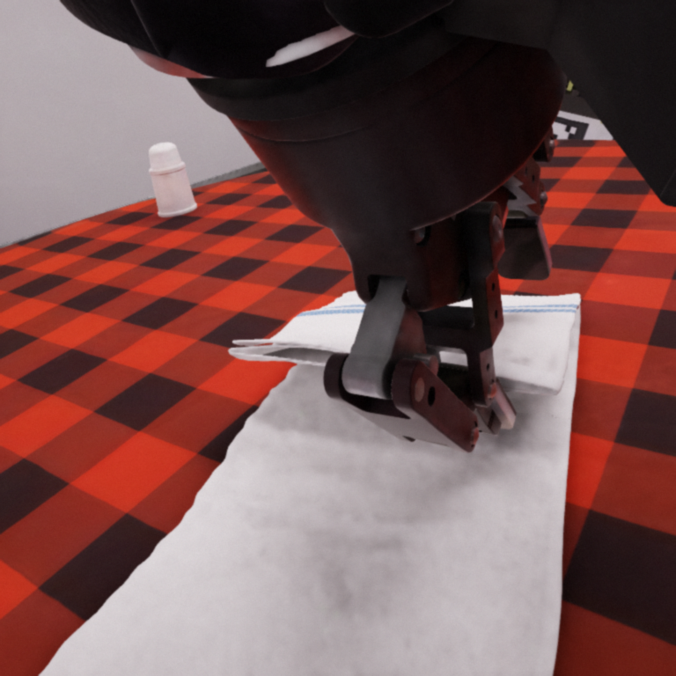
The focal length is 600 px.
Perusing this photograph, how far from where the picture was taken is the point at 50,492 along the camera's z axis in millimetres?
265

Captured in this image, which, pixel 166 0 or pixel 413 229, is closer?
pixel 166 0

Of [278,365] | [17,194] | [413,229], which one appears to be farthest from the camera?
[17,194]

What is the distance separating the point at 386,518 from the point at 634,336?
17.4cm

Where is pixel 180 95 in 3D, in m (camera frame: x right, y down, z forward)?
(-0.388, -0.595, 1.474)

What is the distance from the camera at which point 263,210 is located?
2.036 ft

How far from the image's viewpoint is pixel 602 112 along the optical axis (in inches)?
3.08

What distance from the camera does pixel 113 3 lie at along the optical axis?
8.5 centimetres

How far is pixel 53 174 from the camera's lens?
1.331 metres

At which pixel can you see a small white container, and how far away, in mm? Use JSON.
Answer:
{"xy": [165, 183], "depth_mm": 638}

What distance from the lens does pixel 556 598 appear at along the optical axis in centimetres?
17.8

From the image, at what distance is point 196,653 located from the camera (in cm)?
18.0

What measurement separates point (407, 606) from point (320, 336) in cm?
11.7

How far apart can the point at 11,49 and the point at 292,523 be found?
4.438 feet

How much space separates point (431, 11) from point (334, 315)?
0.729ft

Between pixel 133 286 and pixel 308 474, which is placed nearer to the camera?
pixel 308 474

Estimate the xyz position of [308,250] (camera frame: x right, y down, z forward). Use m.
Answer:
(-0.024, -0.072, 0.493)

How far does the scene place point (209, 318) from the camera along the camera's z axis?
0.403m
